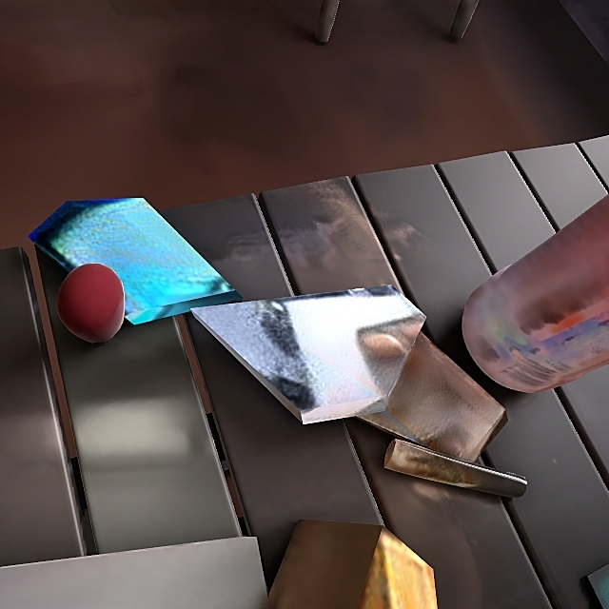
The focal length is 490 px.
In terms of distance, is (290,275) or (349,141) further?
(349,141)

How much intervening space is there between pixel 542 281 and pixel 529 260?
0.051 feet

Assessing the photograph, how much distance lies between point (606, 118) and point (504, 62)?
26.4cm

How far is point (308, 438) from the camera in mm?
222

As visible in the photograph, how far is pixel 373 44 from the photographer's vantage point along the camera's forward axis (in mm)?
1049

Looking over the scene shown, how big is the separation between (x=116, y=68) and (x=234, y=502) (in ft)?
2.51

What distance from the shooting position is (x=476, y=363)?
0.26 meters

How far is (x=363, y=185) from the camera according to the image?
28.7 cm

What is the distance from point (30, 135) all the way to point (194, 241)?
0.70 meters

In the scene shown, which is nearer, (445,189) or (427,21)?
(445,189)

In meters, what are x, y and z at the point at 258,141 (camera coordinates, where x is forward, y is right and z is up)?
(0.879, -0.083, 0.294)

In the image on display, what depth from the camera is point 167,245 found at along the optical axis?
23.3 cm

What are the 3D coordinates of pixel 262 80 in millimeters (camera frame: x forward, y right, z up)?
(941, -82, 432)

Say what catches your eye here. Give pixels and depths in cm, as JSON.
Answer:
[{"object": "small white packet", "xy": [368, 331], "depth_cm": 22.7}, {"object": "chair", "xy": [324, 22], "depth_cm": 97.2}, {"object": "thin dark brown bar", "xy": [490, 481], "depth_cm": 22.2}]

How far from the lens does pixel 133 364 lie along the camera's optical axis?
0.22m

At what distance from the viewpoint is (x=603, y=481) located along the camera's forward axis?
24.7cm

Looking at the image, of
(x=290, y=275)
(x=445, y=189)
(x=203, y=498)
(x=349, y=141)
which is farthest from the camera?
(x=349, y=141)

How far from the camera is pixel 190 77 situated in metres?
0.91
